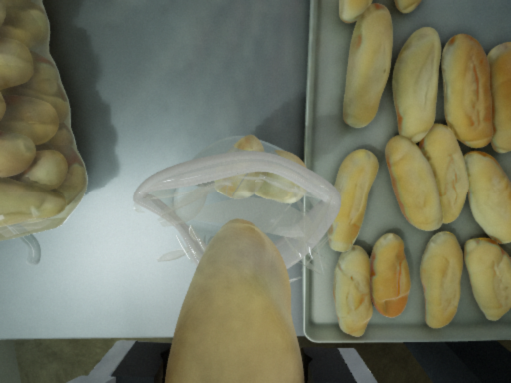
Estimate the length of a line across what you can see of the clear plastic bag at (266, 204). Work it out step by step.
Actual size ~ 17.2 cm
Edges: (132, 195), (340, 209)
Size in pixels = sqrt((340 - 132)**2 + (209 - 195)**2) = 208 px
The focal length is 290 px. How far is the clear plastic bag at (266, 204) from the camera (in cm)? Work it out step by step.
Distance = focal length * actual size / size in pixels = 290 * 17.2 / 208 = 24.0 cm
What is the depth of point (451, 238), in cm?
44.3
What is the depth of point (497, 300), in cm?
45.4
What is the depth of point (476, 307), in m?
0.491
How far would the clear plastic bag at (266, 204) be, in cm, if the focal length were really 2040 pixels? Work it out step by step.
Distance = focal length * actual size / size in pixels = 2040 * 17.2 / 208 = 168.7 cm
